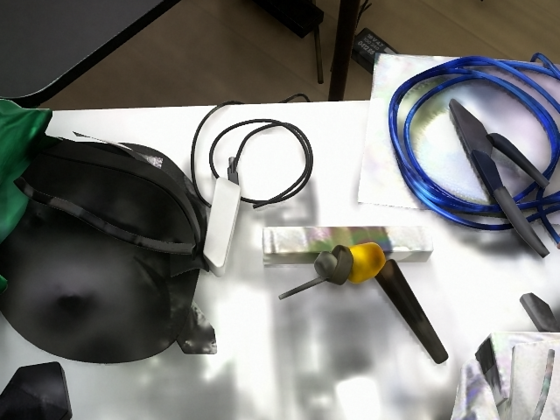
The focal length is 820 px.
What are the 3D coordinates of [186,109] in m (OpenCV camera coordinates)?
(-0.100, -0.108, 0.881)

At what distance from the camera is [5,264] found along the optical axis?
30.83 inches

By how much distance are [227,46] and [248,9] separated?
0.396ft

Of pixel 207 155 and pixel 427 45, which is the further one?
pixel 427 45

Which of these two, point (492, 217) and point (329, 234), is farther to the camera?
point (492, 217)

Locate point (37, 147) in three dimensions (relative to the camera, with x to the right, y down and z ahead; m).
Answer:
(-0.228, -0.059, 0.768)

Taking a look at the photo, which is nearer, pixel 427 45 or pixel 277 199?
pixel 277 199

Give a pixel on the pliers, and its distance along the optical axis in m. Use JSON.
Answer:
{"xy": [479, 157], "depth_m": 0.850}

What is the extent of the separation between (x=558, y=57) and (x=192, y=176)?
1324 mm

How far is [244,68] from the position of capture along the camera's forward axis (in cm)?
182.0

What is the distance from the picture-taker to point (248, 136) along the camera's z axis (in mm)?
861

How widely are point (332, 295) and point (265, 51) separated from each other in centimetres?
114.6

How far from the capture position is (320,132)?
0.88 metres

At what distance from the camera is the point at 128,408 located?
2.397ft

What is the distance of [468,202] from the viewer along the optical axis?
84.0cm

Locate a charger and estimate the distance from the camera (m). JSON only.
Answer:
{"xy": [213, 253], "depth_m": 0.775}

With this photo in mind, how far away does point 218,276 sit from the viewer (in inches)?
31.14

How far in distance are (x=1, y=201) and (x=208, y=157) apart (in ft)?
0.69

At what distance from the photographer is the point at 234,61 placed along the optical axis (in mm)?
1828
